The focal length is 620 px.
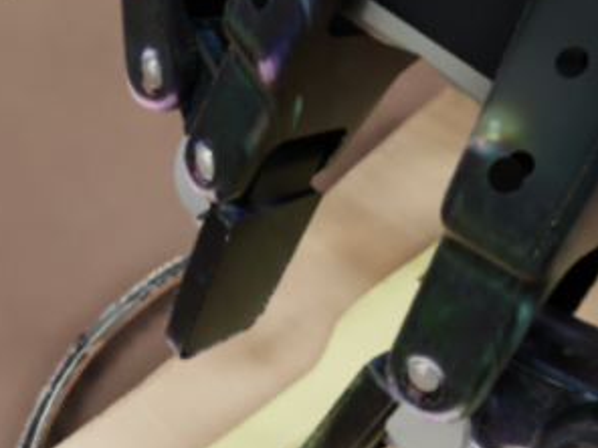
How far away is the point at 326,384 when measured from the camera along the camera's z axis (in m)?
0.140

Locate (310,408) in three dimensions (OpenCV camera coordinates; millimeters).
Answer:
(2, 41, 136)

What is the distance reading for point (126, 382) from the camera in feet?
0.534

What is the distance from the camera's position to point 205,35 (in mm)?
99

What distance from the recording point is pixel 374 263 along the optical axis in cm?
16.7

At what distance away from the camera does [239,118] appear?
0.284ft

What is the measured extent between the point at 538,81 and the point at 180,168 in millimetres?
60

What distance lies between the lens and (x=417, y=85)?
227mm

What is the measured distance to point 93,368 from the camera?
0.540 ft

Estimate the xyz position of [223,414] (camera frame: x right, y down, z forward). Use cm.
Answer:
(-1.9, 4.5, 14.3)

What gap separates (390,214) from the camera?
0.176 metres

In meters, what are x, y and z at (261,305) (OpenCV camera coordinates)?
(-0.009, 0.017, 0.130)

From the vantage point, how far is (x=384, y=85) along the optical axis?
0.324ft
